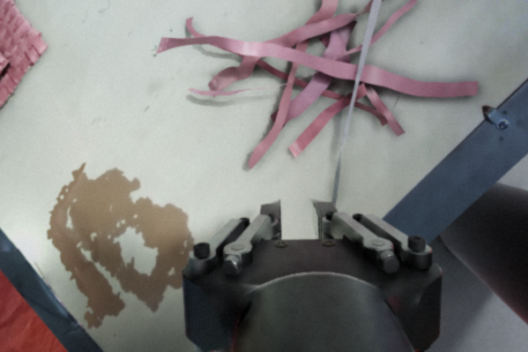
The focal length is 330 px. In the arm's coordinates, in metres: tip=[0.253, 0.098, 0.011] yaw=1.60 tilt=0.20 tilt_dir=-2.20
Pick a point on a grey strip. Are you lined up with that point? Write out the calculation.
Grey strip: at (374, 13)
Going straight down, the gripper lands at: (302, 189)
Offset right in the picture ≈ 0.063 m
Offset up in the picture ≈ 0.137 m
Picture right, in the arm's axes = (cos(yaw), sin(yaw)) = (cos(1.60), sin(1.60)) = (-0.029, 1.000)
Picture up, in the arm's axes = (-sin(yaw), cos(yaw)) = (-1.000, -0.029)
Move = offset right × picture right + offset up × picture up = 0.063 × (-0.029, 1.000) + 0.137 × (-1.000, -0.029) = (-0.139, 0.059) m
Goal = tip + move = (0.253, 0.098) + (-0.139, 0.059) = (0.114, 0.157) m
Length of the move = √((-0.139)² + 0.059²) = 0.151 m
Lined up (within 0.02 m)? 0.151 ≥ 0.02, so no
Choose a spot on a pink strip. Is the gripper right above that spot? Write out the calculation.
Pink strip: at (342, 18)
Going straight down, the gripper lands at: (302, 189)
Offset right in the picture ≈ 0.040 m
Offset up in the picture ≈ 0.143 m
Picture right, in the arm's axes = (cos(yaw), sin(yaw)) = (cos(1.60), sin(1.60)) = (-0.029, 1.000)
Picture up, in the arm's axes = (-sin(yaw), cos(yaw)) = (-1.000, -0.029)
Move = offset right × picture right + offset up × picture up = 0.040 × (-0.029, 1.000) + 0.143 × (-1.000, -0.029) = (-0.144, 0.036) m
Goal = tip + move = (0.253, 0.098) + (-0.144, 0.036) = (0.109, 0.134) m
Length of the move = √((-0.144)² + 0.036²) = 0.148 m
Lined up (within 0.02 m)? 0.148 ≥ 0.02, so no
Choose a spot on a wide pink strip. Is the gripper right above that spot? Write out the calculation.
Wide pink strip: at (299, 101)
Going straight down, the gripper lands at: (302, 189)
Offset right in the picture ≈ 0.001 m
Offset up in the picture ≈ 0.078 m
Picture right, in the arm's axes = (cos(yaw), sin(yaw)) = (cos(1.60), sin(1.60)) = (-0.029, 1.000)
Picture up, in the arm's axes = (-sin(yaw), cos(yaw)) = (-1.000, -0.029)
Move = offset right × picture right + offset up × picture up = 0.001 × (-0.029, 1.000) + 0.078 × (-1.000, -0.029) = (-0.078, -0.001) m
Goal = tip + move = (0.253, 0.098) + (-0.078, -0.001) = (0.175, 0.097) m
Length of the move = √((-0.078)² + (-0.001)²) = 0.078 m
Lined up (within 0.02 m)? 0.078 ≥ 0.02, so no
